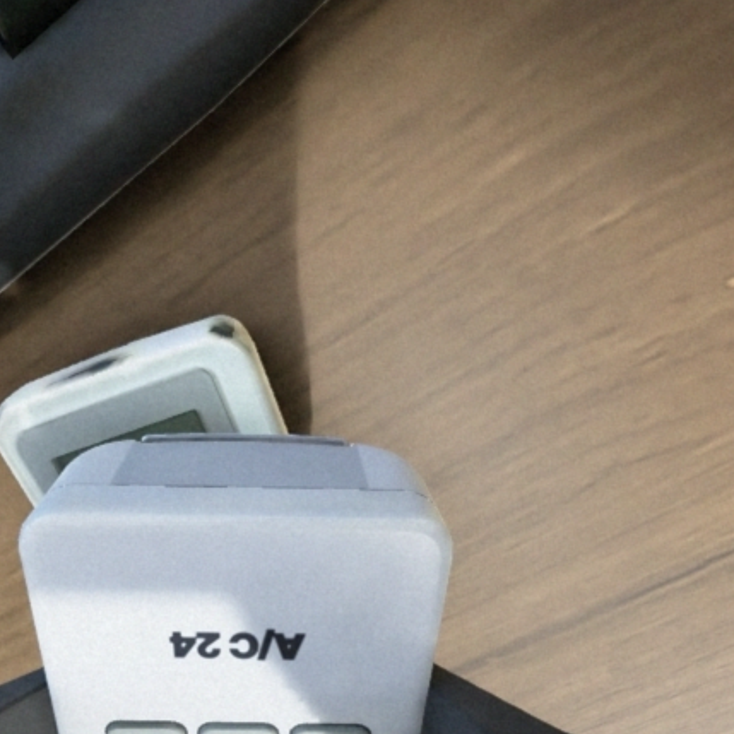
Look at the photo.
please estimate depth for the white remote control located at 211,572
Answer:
0.048 metres.
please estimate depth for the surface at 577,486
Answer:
0.117 metres.
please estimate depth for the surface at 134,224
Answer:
0.082 metres.
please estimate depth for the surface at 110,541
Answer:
0.045 metres.
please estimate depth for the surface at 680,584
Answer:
0.132 metres.
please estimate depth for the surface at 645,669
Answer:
0.142 metres.
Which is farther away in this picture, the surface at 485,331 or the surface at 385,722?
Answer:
The surface at 485,331.
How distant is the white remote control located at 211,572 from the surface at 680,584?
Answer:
0.125 metres.
